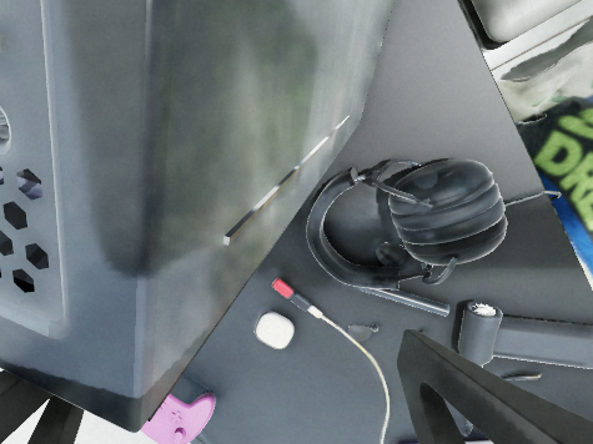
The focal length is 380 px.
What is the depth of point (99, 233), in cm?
5.4
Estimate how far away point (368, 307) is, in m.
0.54
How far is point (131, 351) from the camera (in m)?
0.06
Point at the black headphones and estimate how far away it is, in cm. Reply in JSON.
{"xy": [440, 207], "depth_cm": 37.3}
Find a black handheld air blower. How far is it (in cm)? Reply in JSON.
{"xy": [583, 343], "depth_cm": 43.3}
